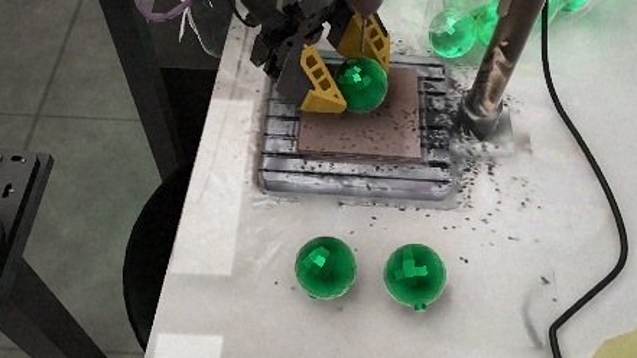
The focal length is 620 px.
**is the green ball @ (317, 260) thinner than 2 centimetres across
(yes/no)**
no

